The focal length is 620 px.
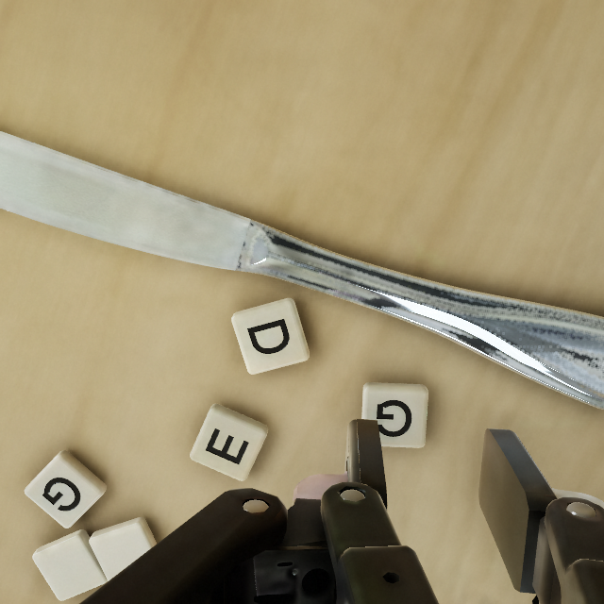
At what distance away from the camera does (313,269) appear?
17.4cm

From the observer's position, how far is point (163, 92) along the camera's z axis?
172mm

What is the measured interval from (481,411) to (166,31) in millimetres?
141

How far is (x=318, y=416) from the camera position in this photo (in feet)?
0.624

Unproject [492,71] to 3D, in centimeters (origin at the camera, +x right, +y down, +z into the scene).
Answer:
(5.1, -6.2, 16.6)

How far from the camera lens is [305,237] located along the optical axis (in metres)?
0.179

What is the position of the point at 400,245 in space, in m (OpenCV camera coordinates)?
(0.028, -0.016, 0.178)

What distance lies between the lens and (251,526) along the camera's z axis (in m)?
0.108

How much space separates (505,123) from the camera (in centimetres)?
16.9

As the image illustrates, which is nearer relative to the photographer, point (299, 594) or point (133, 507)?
point (299, 594)

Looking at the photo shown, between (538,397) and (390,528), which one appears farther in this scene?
(538,397)

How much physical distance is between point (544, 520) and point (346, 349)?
77 millimetres

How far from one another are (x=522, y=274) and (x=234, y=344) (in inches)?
3.39

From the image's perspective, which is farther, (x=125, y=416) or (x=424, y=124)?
(x=125, y=416)

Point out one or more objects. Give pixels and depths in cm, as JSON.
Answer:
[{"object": "silver table knife", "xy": [84, 200], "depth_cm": 17.7}]

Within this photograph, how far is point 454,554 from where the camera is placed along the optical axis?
198 mm

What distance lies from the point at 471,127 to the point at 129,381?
0.124 meters

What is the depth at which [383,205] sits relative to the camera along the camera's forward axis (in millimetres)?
176
